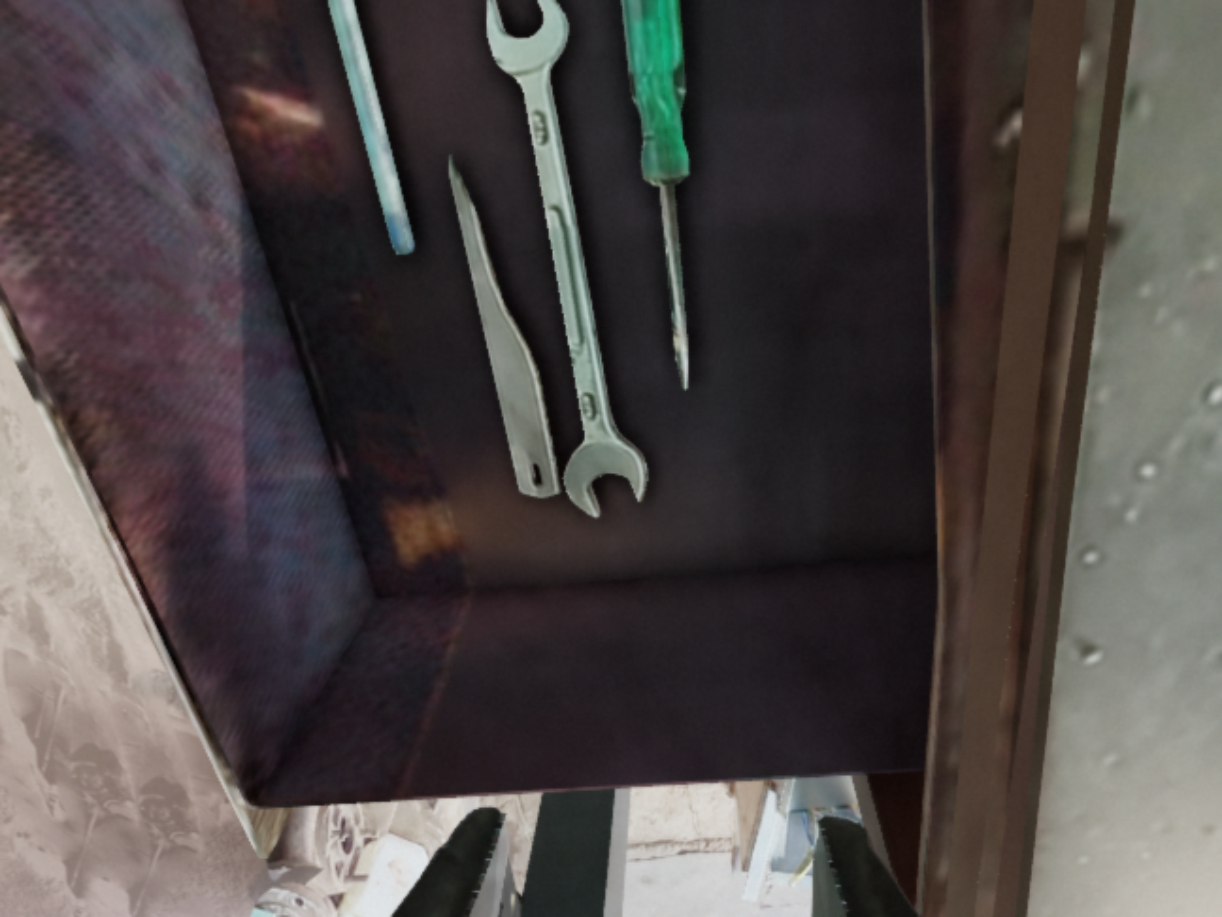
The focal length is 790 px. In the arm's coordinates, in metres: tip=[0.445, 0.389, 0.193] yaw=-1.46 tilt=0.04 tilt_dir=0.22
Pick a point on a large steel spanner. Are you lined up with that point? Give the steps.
Large steel spanner: pixel (517, 63)
Where the gripper would land: (675, 325)
Offset right in the picture ~ -0.057 m
Offset up in the picture ~ 0.092 m
Picture right, in the arm's axes = (cos(yaw), sin(yaw)) = (cos(-1.46), sin(-1.46)) = (0.111, -0.994)
Picture up, in the arm's axes = (-sin(yaw), cos(yaw)) = (0.994, 0.111)
Move = offset right * picture right + offset up * picture up = -0.057 * (0.111, -0.994) + 0.092 * (0.994, 0.111) = (0.085, 0.067) m
Target = tip + move = (0.445, 0.389) + (0.085, 0.067) = (0.530, 0.456) m
Length of the move = sqrt(0.085**2 + 0.067**2) = 0.108 m
Lined up (within 0.02 m)? 0.108 >= 0.02, so no
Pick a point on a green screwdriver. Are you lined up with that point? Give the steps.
Green screwdriver: pixel (640, 0)
Where the gripper would land: (675, 325)
Offset right in the picture ~ -0.014 m
Offset up in the picture ~ 0.110 m
Picture right, in the arm's axes = (cos(yaw), sin(yaw)) = (cos(-1.46), sin(-1.46)) = (0.111, -0.994)
Picture up, in the arm's axes = (-sin(yaw), cos(yaw)) = (0.994, 0.111)
Move = offset right * picture right + offset up * picture up = -0.014 * (0.111, -0.994) + 0.110 * (0.994, 0.111) = (0.108, 0.026) m
Target = tip + move = (0.445, 0.389) + (0.108, 0.026) = (0.553, 0.415) m
Length of the move = sqrt(0.108**2 + 0.026**2) = 0.111 m
Lined up (within 0.02 m)? 0.111 >= 0.02, so no
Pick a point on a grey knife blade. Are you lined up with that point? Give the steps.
Grey knife blade: pixel (530, 412)
Where the gripper would land: (675, 325)
Offset right in the picture ~ -0.061 m
Offset up in the picture ~ -0.040 m
Picture right, in the arm's axes = (cos(yaw), sin(yaw)) = (cos(-1.46), sin(-1.46)) = (0.111, -0.994)
Picture up, in the arm's axes = (-sin(yaw), cos(yaw)) = (0.994, 0.111)
Move = offset right * picture right + offset up * picture up = -0.061 * (0.111, -0.994) + (-0.040) * (0.994, 0.111) = (-0.047, 0.056) m
Target = tip + move = (0.445, 0.389) + (-0.047, 0.056) = (0.398, 0.445) m
Length of the move = sqrt((-0.047)**2 + 0.056**2) = 0.073 m
Lined up (within 0.02 m)? 0.073 >= 0.02, so no
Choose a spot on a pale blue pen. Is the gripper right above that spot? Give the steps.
Pale blue pen: pixel (370, 123)
Where the gripper would land: (675, 325)
Offset right in the picture ~ -0.113 m
Offset up in the picture ~ 0.072 m
Picture right, in the arm's axes = (cos(yaw), sin(yaw)) = (cos(-1.46), sin(-1.46)) = (0.111, -0.994)
Picture up, in the arm's axes = (-sin(yaw), cos(yaw)) = (0.994, 0.111)
Move = offset right * picture right + offset up * picture up = -0.113 * (0.111, -0.994) + 0.072 * (0.994, 0.111) = (0.059, 0.120) m
Target = tip + move = (0.445, 0.389) + (0.059, 0.120) = (0.504, 0.509) m
Length of the move = sqrt(0.059**2 + 0.120**2) = 0.134 m
Lined up (within 0.02 m)? 0.134 >= 0.02, so no
